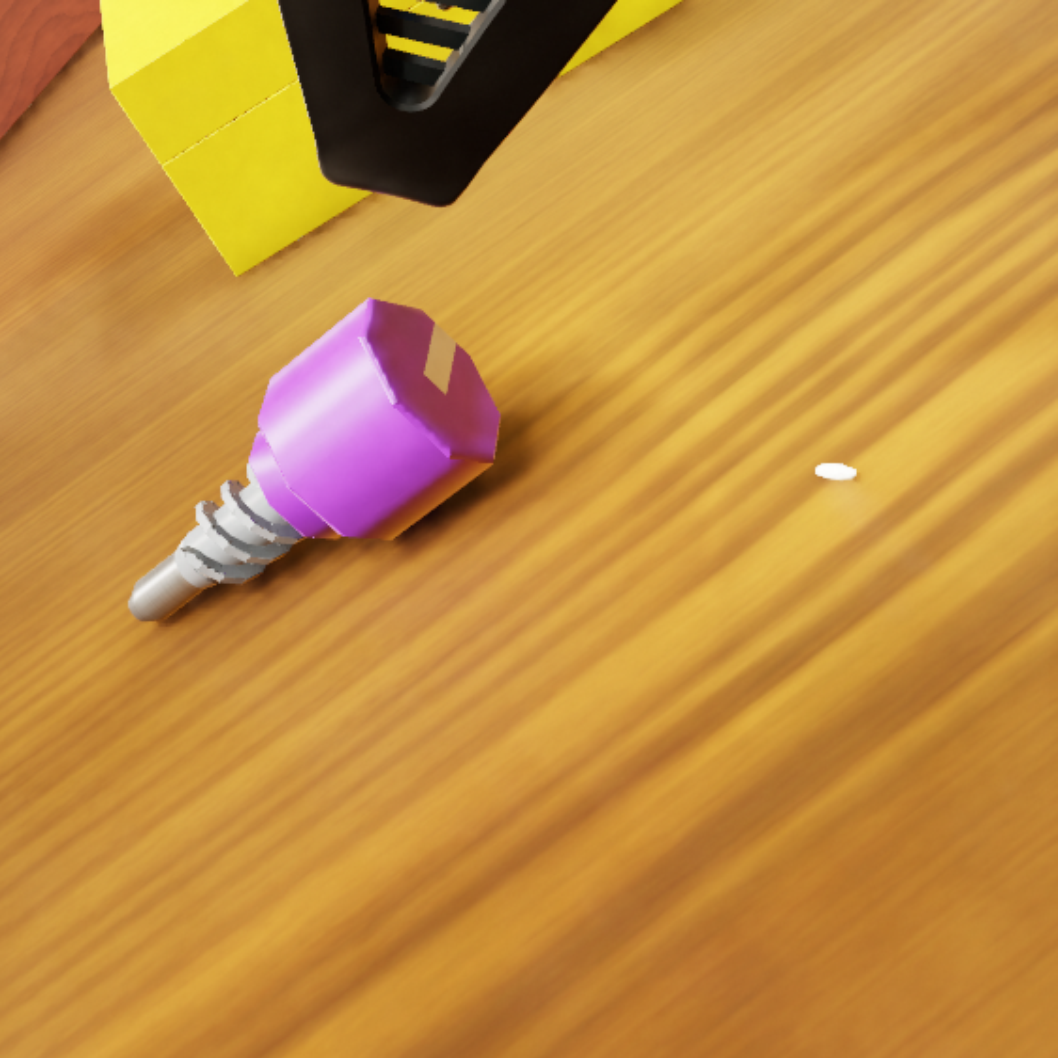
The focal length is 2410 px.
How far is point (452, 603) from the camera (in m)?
0.290
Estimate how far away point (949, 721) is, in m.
0.223
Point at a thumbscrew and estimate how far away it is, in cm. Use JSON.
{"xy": [336, 475], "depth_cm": 29.7}
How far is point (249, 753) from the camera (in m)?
0.289
